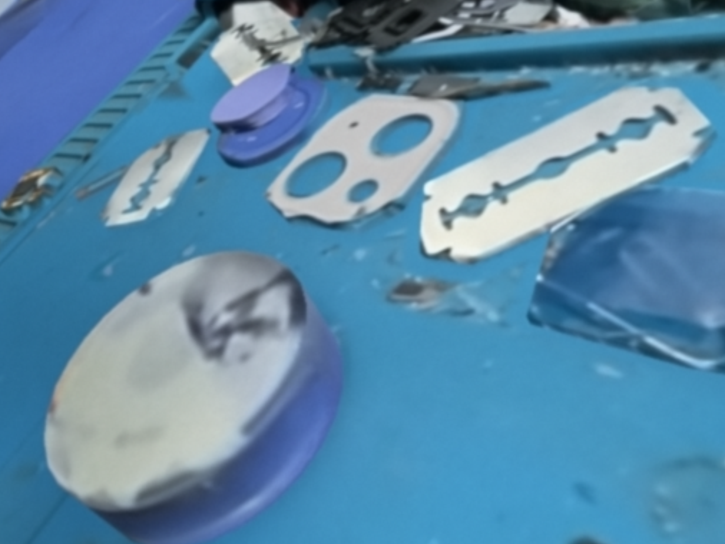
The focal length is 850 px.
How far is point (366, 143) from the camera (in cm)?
17.0
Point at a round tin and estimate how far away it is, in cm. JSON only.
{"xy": [208, 400], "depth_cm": 11.8}
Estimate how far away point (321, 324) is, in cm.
12.9
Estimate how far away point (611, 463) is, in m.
0.10
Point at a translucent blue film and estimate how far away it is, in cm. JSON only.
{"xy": [687, 279], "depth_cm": 10.8}
